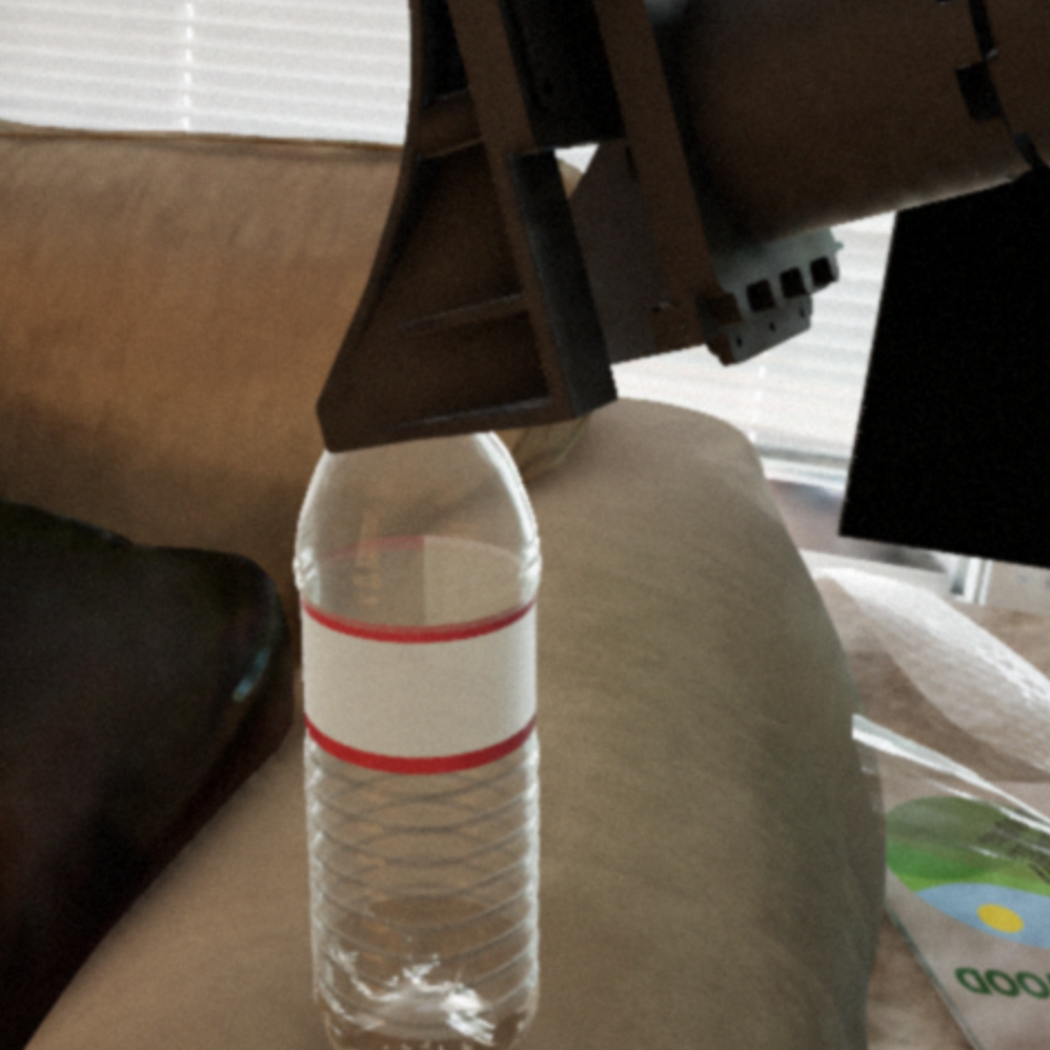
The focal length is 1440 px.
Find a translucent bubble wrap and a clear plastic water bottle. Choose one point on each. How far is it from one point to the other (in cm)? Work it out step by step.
Translucent bubble wrap: at (931, 638), depth ≈ 90.5 cm
Clear plastic water bottle: at (394, 953), depth ≈ 37.6 cm
Gap in the image plane ≈ 35.2 cm
Depth gap = 90.5 − 37.6 = 52.9 cm
Distance = √(gap in the image plane² + depth gap²) = √(35.2² + 52.9²) = 63.5 cm
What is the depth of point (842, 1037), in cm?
50.8
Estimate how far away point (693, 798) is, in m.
0.549
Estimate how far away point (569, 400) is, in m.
0.272
